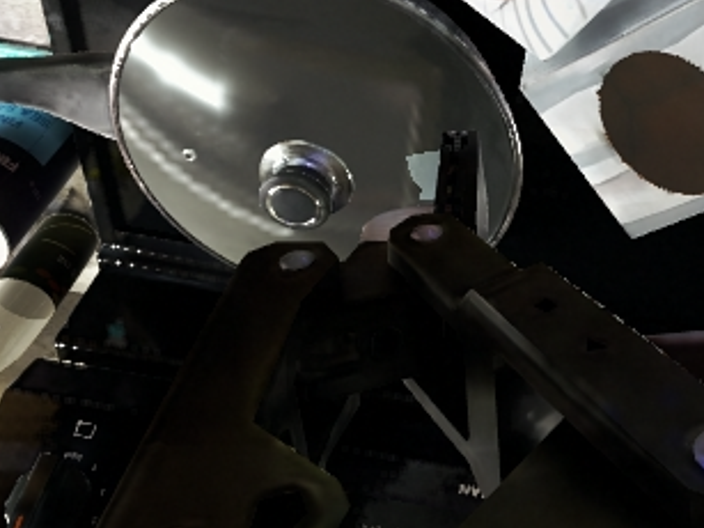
**Question:** Estimate the distance between the camera and the black frying pan at 44,83.
A: 54.1 cm B: 31.6 cm
**Answer:** A

**Question:** what is distance between the black frying pan at 44,83 and the surface at 141,343
A: 13.0 cm B: 89.7 cm C: 24.8 cm D: 47.1 cm
**Answer:** C

**Question:** Calculate the distance from the surface at 558,480 to the surface at 631,471.
**Answer:** 0.9 cm

